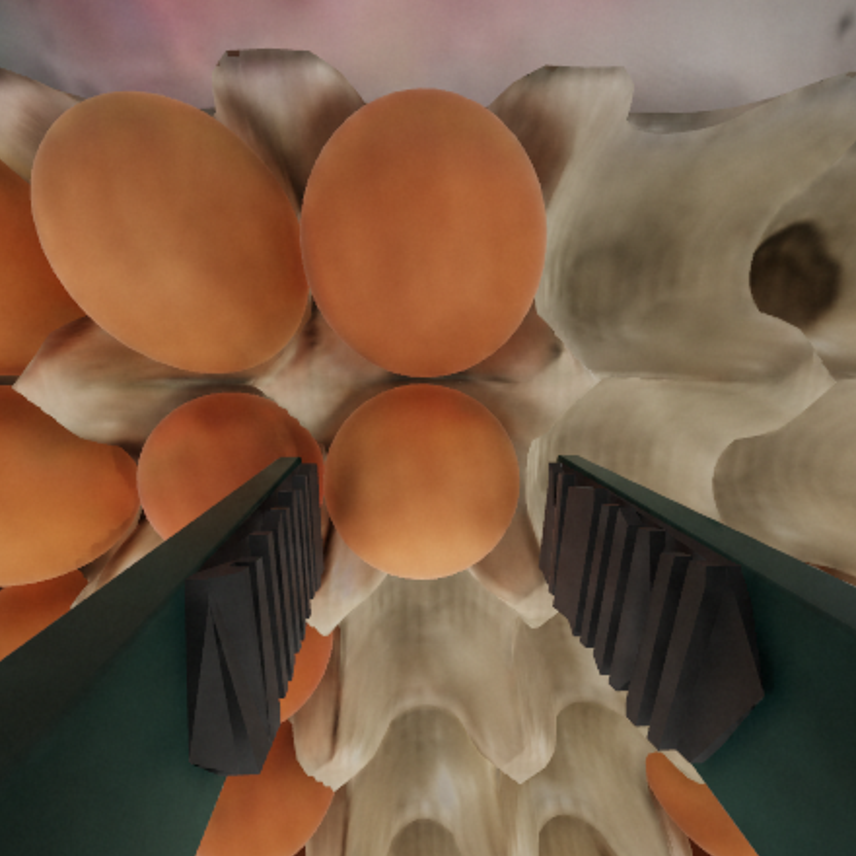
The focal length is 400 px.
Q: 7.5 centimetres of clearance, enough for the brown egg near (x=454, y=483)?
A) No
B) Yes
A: B)
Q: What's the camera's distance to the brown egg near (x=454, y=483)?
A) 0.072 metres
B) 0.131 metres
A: A)
